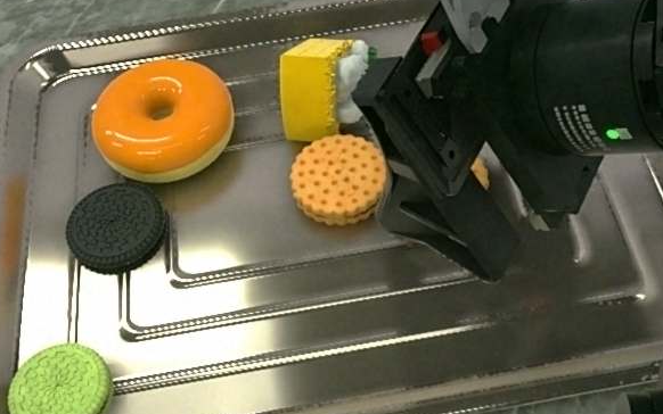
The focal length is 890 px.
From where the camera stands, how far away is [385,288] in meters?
0.406

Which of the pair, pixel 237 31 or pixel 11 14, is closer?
pixel 237 31

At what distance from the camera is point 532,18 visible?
1.017ft

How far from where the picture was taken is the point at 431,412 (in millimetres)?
361

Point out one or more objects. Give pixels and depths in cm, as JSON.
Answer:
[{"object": "orange donut", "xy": [141, 107], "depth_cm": 44.9}, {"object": "orange cookie", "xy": [334, 182], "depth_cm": 42.7}, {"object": "black cookie", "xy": [121, 217], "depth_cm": 42.7}, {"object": "green cookie", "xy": [71, 371], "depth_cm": 38.6}]

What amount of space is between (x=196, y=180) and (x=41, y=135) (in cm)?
9.2

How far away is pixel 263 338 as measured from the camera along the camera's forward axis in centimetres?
39.9

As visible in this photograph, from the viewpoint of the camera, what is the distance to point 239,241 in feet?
1.403

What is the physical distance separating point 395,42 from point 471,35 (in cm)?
19.8

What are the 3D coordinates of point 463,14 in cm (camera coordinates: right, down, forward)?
(4.3, -6.3, 28.7)

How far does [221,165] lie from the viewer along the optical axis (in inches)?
17.86

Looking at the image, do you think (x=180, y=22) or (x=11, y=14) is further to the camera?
(x=11, y=14)

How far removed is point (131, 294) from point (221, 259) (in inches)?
1.70

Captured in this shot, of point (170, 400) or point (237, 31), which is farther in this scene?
point (237, 31)

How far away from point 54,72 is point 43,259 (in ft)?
0.392

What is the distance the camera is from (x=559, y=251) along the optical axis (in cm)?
40.8

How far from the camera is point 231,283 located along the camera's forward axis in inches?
16.37

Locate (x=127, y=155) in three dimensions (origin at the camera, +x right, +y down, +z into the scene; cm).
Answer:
(-9.7, -2.5, 43.3)
